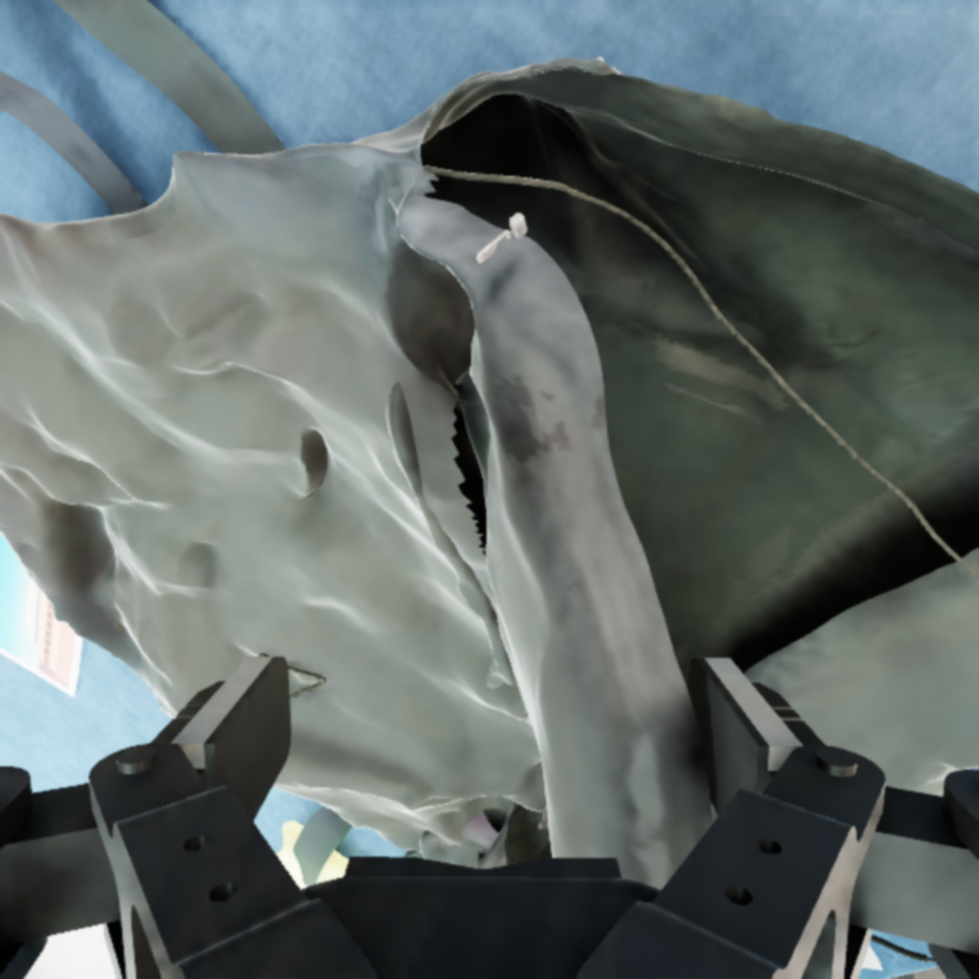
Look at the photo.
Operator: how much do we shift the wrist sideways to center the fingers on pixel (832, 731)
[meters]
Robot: right 0.12 m
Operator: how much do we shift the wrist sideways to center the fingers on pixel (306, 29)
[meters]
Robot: left 0.06 m
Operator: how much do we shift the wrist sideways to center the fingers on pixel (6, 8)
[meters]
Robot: left 0.17 m
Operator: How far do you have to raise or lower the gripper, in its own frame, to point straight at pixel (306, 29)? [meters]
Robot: up 0.17 m
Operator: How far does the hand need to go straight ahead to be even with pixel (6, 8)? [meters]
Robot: 0.14 m
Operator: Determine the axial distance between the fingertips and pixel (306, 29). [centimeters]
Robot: 11 cm
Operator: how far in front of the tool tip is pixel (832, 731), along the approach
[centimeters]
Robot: 9 cm
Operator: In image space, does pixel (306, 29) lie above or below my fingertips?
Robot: above
